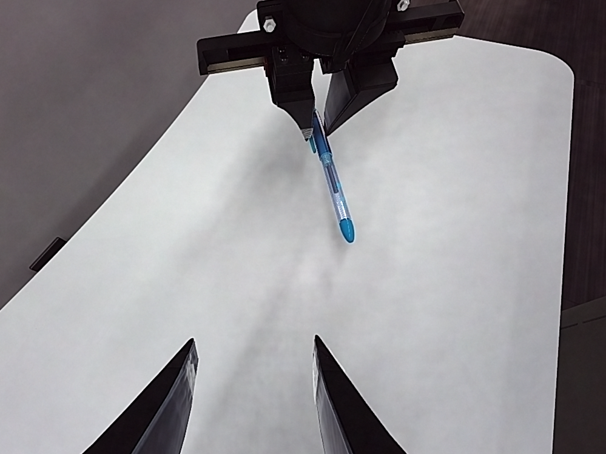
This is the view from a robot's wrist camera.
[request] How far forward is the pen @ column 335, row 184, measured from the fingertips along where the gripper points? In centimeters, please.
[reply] 14.5 centimeters
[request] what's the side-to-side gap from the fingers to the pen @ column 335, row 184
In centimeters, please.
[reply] 6.0 centimeters to the right
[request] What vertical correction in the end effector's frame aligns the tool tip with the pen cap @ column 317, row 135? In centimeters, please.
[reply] 5.6 centimeters up
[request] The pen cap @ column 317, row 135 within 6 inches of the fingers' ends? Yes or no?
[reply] no
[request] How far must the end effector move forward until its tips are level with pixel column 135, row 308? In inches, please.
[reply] 4.3 inches
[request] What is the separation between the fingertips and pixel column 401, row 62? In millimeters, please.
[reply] 429 millimeters
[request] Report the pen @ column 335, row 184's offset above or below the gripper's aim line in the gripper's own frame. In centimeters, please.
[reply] 2.4 centimeters up
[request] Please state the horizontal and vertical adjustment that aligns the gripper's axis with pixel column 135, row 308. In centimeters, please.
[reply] 11.7 centimeters to the left, then 7.6 centimeters down
